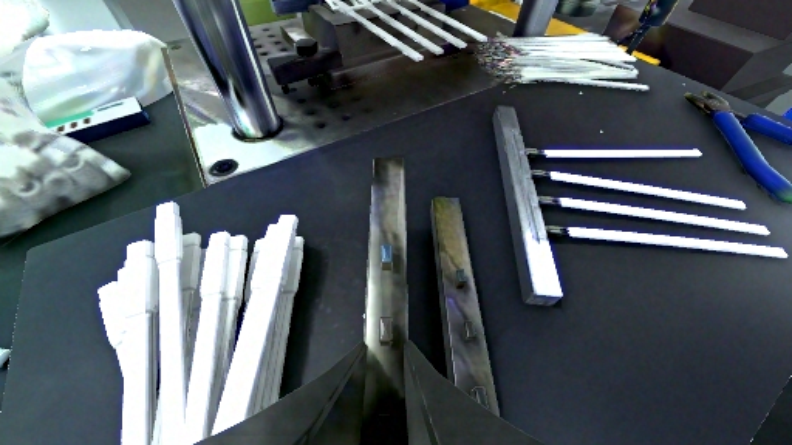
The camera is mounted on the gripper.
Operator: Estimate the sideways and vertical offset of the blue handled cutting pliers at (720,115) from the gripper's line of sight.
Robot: Slide 31.6 cm right and 4.2 cm up.
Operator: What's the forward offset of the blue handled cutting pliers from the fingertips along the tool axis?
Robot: Roughly 22.2 cm.
